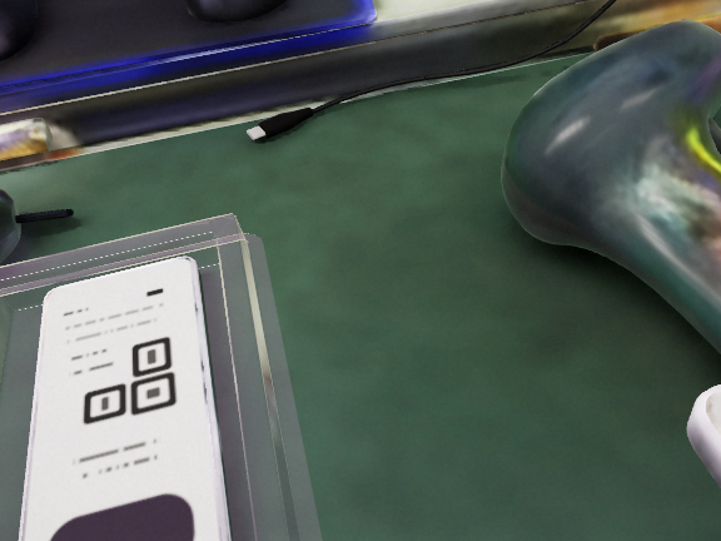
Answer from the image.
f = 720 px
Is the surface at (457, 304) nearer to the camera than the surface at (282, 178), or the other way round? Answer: The surface at (457, 304).
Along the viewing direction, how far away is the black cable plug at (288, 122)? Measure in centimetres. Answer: 36.3 cm.
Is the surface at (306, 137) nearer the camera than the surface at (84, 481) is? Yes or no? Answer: No.
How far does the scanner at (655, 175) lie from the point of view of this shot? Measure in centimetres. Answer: 24.3 cm.
